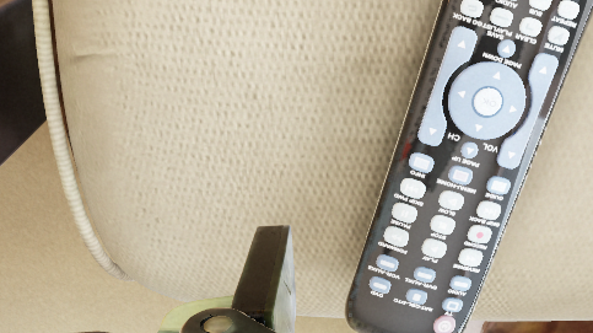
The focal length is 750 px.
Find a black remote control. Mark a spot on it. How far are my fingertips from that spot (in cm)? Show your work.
Where the fingertips would meet: at (483, 235), depth ≈ 17.2 cm
Black remote control: at (467, 177), depth ≈ 25.5 cm
Ahead = object depth − fingertip depth = 25.5 − 17.2 = 8.3 cm
Right of the fingertips ≈ 0.6 cm
Down from the fingertips ≈ -2.2 cm
Total distance = √(ahead² + right² + down²) = √(8.3² + 0.6² + (-2.2)²) = 8.6 cm
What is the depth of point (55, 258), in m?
1.12
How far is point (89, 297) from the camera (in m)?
1.16
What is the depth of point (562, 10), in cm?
23.5
